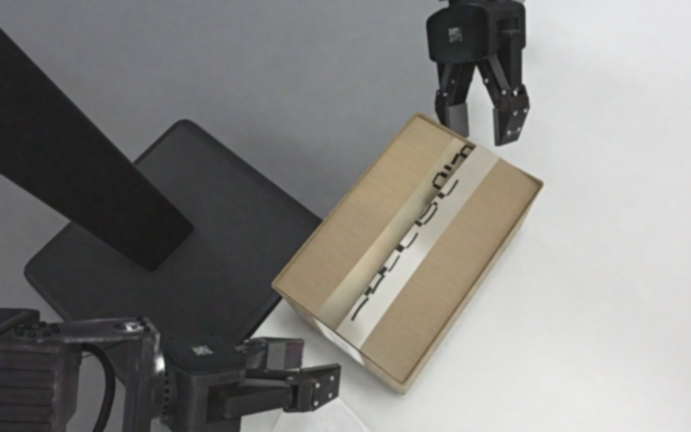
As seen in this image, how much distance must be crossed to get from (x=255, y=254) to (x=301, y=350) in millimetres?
741

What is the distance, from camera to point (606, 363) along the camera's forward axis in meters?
0.499

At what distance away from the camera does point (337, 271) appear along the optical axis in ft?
1.484

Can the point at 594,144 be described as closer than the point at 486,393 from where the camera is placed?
No

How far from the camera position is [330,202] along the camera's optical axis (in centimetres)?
148.8

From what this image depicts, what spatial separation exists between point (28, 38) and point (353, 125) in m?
1.276

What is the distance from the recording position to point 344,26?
5.731 ft

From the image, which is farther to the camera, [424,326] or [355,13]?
[355,13]

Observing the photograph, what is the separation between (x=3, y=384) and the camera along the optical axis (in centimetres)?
32.1

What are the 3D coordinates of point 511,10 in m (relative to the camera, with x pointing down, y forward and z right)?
(-0.186, 0.470, 0.150)

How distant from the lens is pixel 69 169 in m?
0.852

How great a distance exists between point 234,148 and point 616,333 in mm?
1290

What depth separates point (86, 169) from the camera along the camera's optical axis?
87.8 centimetres

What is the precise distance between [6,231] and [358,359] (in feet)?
4.913

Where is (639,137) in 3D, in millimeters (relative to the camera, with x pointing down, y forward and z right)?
(-89, 589, 333)

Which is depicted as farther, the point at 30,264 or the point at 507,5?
the point at 30,264

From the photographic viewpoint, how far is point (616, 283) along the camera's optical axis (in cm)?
52.8
